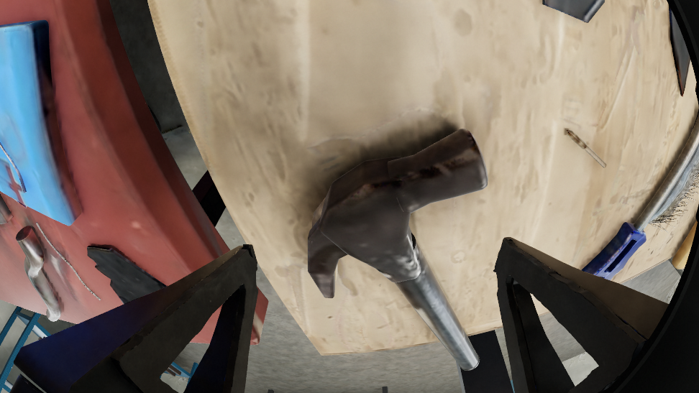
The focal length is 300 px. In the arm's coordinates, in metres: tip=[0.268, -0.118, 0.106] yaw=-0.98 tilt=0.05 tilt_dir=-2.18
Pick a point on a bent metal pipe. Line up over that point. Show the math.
Bent metal pipe: pixel (53, 302)
Where the gripper would land: (372, 200)
Error right in the picture: about -0.401 m
Error up in the picture: about -0.165 m
Picture right, in the arm's axes = (cos(yaw), sin(yaw)) = (cos(-0.98), sin(-0.98)) = (0.557, -0.830)
Picture up, in the arm's axes = (-sin(yaw), cos(yaw)) = (0.830, 0.557)
Move = error right * picture right + error up * picture up = -0.401 * (0.557, -0.830) + (-0.165) * (0.830, 0.557) = (-0.360, 0.241) m
New position = tip + move = (0.268, -0.118) + (-0.360, 0.241) = (-0.092, 0.123) m
Distance to move = sqrt((-0.360)^2 + 0.241^2) = 0.433 m
Lined up already (within 0.02 m)? 0.433 >= 0.02, so no
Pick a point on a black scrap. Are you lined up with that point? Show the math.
Black scrap: pixel (111, 263)
Where the gripper would land: (372, 200)
Error right in the picture: about -0.198 m
Error up in the picture: about -0.066 m
Picture right, in the arm's axes = (cos(yaw), sin(yaw)) = (cos(-0.98), sin(-0.98)) = (0.557, -0.830)
Picture up, in the arm's axes = (-sin(yaw), cos(yaw)) = (0.830, 0.557)
Move = error right * picture right + error up * picture up = -0.198 * (0.557, -0.830) + (-0.066) * (0.830, 0.557) = (-0.165, 0.128) m
New position = tip + move = (0.268, -0.118) + (-0.165, 0.128) = (0.103, 0.010) m
Distance to move = sqrt((-0.165)^2 + 0.128^2) = 0.209 m
Lined up (within 0.02 m)? 0.209 >= 0.02, so no
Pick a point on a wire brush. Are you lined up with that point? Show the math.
Wire brush: pixel (623, 251)
Where the gripper would land: (372, 200)
Error right in the picture: about 0.217 m
Error up in the picture: about -0.086 m
Picture right, in the arm's axes = (cos(yaw), sin(yaw)) = (cos(-0.98), sin(-0.98)) = (0.557, -0.830)
Picture up, in the arm's axes = (-sin(yaw), cos(yaw)) = (0.830, 0.557)
Move = error right * picture right + error up * picture up = 0.217 * (0.557, -0.830) + (-0.086) * (0.830, 0.557) = (0.049, -0.228) m
New position = tip + move = (0.268, -0.118) + (0.049, -0.228) = (0.317, -0.346) m
Distance to move = sqrt(0.049^2 + (-0.228)^2) = 0.233 m
Lined up (within 0.02 m)? 0.233 >= 0.02, so no
